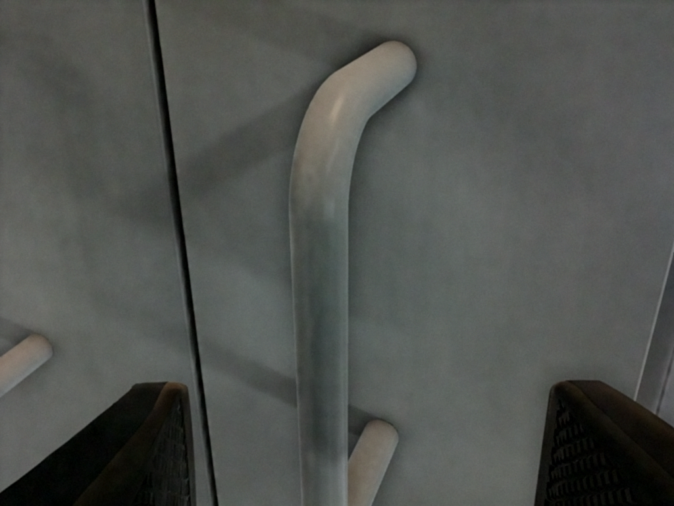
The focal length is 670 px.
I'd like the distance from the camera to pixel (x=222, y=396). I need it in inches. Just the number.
5.1
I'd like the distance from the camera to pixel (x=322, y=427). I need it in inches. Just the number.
3.2
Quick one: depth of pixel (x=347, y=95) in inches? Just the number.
2.7
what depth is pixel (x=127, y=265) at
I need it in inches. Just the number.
4.8
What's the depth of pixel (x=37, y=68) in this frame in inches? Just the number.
4.3
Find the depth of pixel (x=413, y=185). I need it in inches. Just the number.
3.7
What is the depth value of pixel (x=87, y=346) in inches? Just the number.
5.4
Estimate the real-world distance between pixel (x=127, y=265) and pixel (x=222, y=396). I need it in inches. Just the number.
1.2
